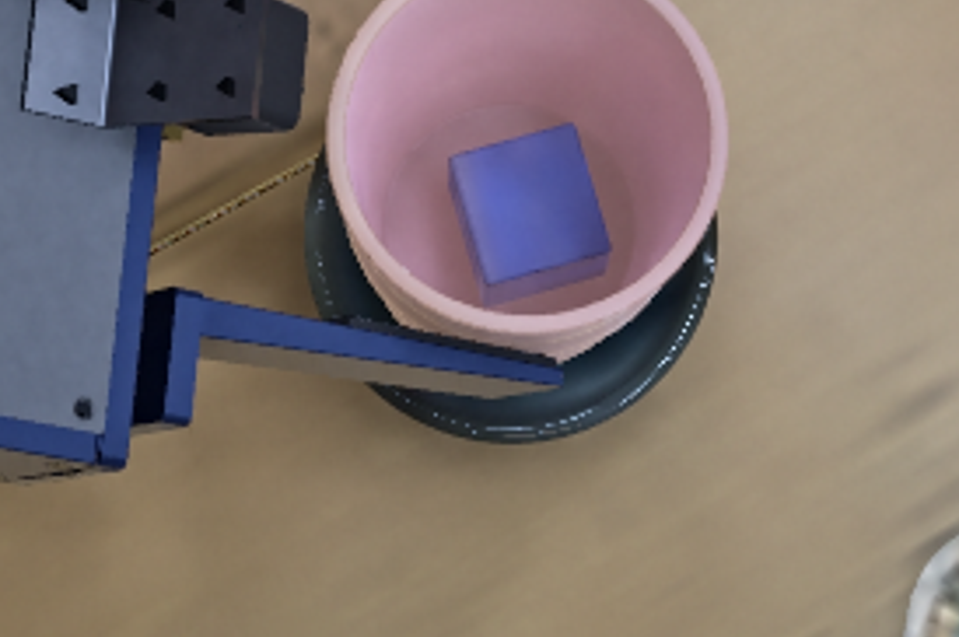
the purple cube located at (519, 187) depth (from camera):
0.908 m.
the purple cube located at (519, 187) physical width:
0.029 m.
